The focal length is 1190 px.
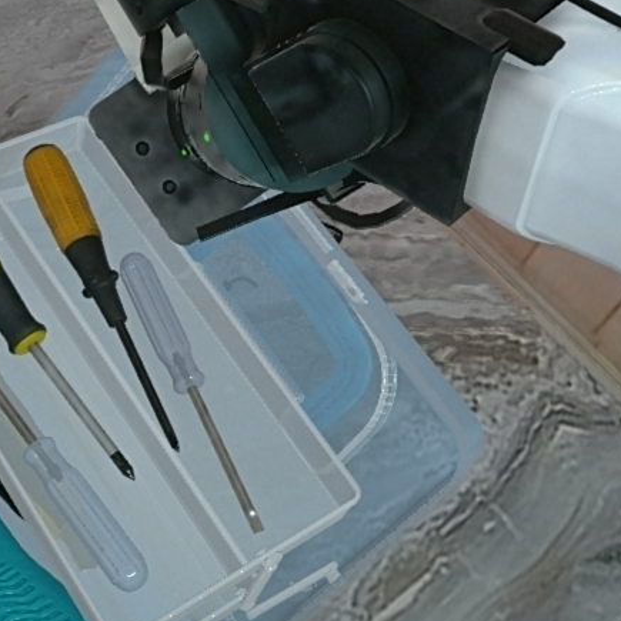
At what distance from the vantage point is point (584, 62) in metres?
0.273

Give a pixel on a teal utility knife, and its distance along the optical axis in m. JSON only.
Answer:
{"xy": [43, 607], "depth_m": 0.498}

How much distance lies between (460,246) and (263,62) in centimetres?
49.4

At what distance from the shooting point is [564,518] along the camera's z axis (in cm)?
70.5

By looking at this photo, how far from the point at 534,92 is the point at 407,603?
432 mm

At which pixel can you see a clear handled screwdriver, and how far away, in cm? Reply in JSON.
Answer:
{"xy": [120, 557], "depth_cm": 46.6}

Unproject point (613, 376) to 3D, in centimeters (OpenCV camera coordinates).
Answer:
(20.6, 4.4, 81.8)

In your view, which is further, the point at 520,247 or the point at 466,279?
the point at 520,247

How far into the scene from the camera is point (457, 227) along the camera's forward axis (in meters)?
0.859

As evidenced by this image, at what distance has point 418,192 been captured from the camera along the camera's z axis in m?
0.314

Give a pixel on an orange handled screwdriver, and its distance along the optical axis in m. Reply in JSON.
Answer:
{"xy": [70, 223], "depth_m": 0.536}

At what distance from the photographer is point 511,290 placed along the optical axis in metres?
0.783

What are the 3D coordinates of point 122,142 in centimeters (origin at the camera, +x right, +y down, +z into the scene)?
(-7.2, -6.5, 45.2)

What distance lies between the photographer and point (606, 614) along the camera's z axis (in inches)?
26.78

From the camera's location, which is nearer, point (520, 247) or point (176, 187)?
point (176, 187)

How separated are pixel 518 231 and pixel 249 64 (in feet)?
0.278

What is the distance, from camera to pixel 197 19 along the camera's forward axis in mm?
348

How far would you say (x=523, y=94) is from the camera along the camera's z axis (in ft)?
0.909

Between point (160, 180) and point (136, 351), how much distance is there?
0.096 meters
